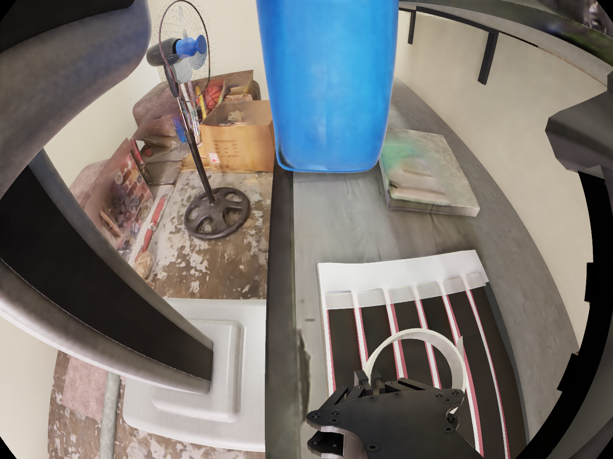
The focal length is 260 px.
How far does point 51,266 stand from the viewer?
17.4 centimetres

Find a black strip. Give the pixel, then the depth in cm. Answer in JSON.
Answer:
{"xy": [341, 319], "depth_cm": 24.4}

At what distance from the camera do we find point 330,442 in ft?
0.333

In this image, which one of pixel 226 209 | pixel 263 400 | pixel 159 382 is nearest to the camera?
pixel 159 382

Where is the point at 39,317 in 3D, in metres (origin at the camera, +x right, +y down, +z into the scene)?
(-0.276, 0.091, 0.146)

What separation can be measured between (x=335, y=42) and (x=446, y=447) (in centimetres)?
33.5

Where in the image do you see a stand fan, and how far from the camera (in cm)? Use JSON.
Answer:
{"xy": [175, 68], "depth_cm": 68.0}

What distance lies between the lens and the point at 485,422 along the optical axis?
15.5 centimetres

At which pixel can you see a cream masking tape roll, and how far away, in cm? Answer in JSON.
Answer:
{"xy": [446, 347], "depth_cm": 17.4}

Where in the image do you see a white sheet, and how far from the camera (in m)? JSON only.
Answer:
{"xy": [368, 282], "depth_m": 0.271}

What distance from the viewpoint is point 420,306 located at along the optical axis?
24.9 centimetres

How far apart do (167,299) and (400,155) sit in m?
0.851

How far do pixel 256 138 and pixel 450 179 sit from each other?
1.369 m

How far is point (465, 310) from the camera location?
0.239 meters

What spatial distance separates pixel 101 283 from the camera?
25.8 centimetres

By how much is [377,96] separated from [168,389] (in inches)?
32.95

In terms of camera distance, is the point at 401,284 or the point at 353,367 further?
the point at 401,284

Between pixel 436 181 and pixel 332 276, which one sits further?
pixel 436 181

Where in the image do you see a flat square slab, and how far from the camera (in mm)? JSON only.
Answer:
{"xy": [409, 155], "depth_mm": 404}

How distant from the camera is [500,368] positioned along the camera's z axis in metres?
0.189

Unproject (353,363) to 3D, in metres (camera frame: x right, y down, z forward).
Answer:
(0.044, 0.126, 0.214)

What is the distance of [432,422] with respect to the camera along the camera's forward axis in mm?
85
